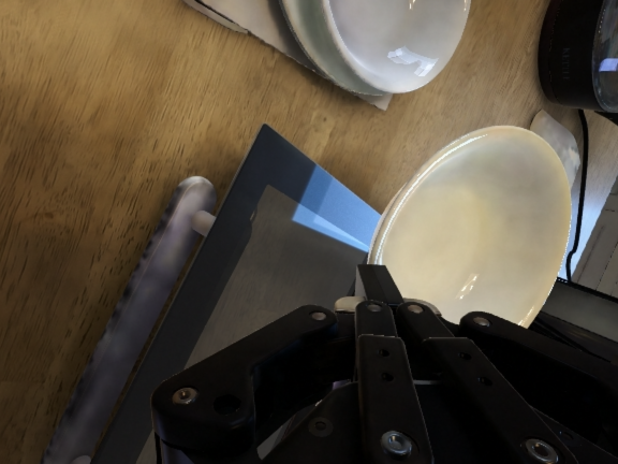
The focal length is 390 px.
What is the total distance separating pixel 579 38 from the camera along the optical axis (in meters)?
0.386

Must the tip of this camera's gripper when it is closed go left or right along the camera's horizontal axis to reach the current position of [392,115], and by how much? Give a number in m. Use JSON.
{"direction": "right", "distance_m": 0.044}

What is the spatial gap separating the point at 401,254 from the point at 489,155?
67mm

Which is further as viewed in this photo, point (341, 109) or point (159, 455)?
point (341, 109)

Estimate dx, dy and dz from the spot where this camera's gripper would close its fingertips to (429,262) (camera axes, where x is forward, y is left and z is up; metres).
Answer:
(0.056, -0.043, 0.005)

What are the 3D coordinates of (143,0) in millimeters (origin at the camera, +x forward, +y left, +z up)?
(210, 91, 126)

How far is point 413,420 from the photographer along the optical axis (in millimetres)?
75

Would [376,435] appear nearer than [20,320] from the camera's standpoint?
Yes

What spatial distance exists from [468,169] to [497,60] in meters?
0.248

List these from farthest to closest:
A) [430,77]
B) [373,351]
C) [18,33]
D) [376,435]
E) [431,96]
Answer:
[431,96], [430,77], [18,33], [373,351], [376,435]

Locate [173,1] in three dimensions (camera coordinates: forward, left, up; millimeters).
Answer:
(218, 77, 130)

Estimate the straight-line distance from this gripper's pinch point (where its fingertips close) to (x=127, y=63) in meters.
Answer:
0.178

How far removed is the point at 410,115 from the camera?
0.346 m

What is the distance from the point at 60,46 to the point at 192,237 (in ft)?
0.390

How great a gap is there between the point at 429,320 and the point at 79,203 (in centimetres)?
19.9

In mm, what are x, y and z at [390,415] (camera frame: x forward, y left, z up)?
(76, -16, -35)

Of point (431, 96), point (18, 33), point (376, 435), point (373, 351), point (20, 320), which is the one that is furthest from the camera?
point (431, 96)

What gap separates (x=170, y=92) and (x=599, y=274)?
5.132ft

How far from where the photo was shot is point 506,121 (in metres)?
0.430

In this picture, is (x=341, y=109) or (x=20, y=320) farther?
(x=341, y=109)

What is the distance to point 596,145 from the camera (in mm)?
566

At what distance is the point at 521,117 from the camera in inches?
17.49

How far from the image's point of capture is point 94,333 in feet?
0.791

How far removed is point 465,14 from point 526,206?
15.8 cm

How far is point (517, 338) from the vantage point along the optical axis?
111mm

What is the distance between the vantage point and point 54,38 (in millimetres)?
192

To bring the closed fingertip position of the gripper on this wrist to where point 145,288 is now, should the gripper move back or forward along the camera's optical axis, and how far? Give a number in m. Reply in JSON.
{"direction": "forward", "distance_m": 0.045}
